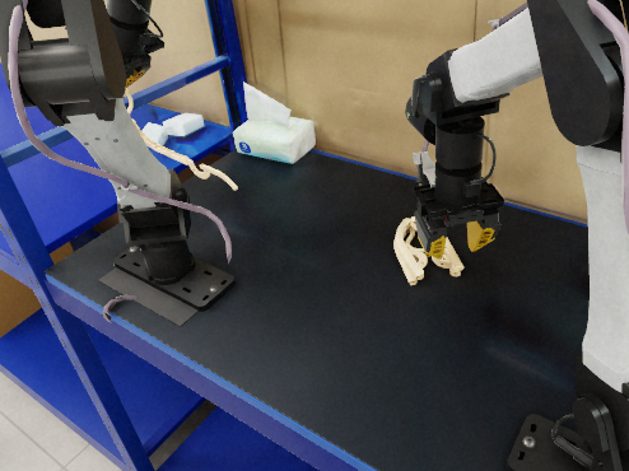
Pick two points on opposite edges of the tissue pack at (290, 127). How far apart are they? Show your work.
True size ~ 13.6 cm
Endpoints: (248, 118), (314, 133)
Size in pixels = sqrt((314 - 248)**2 + (133 - 118)**2) = 68 px
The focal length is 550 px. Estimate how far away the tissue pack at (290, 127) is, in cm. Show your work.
Distance from the camera = focal length * true size / size in pixels = 550 * 13.6 / 68 = 110.0 cm
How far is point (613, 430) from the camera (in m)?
0.443
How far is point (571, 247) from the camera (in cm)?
80.7
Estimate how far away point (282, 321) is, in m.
0.727
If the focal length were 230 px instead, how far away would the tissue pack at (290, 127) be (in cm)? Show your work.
Distance from the camera = focal length * true size / size in pixels = 230 * 13.6 / 68 = 46.0 cm
